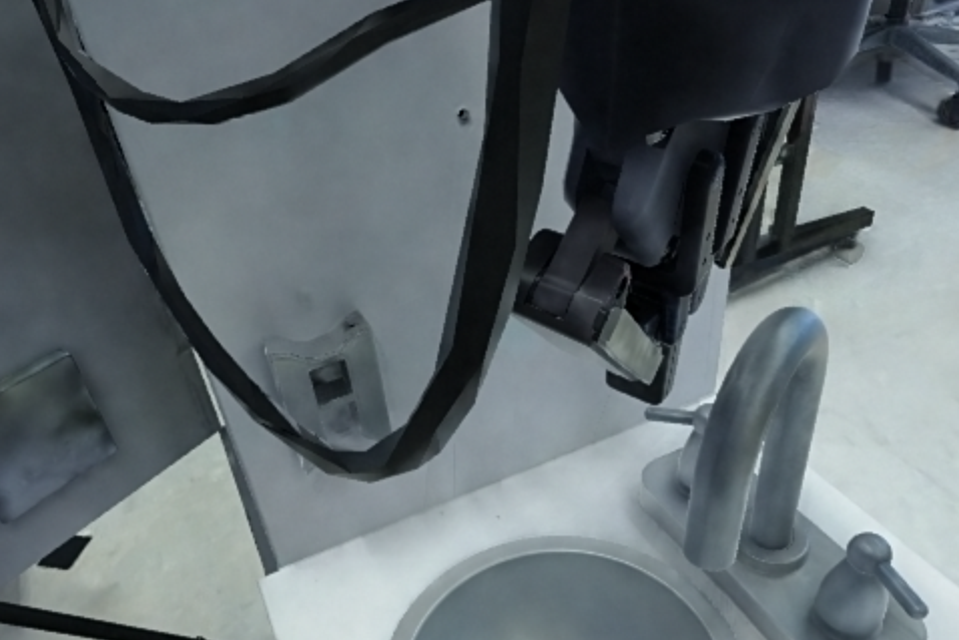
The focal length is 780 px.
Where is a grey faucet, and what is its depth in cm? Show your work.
Location: (777, 380)
Edge pixels: (729, 565), (784, 307)
Size in the image = √((784 − 729)² + (565 − 307)²) = 264 px
Real size ≈ 9.4 cm
Depth = focal length × real size / size in the image = 780 × 9.4 / 264 = 27.8 cm
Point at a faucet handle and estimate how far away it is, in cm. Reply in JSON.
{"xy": [843, 586], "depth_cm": 32.8}
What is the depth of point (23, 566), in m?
0.541
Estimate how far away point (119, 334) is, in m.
0.546
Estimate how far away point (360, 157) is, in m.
0.318
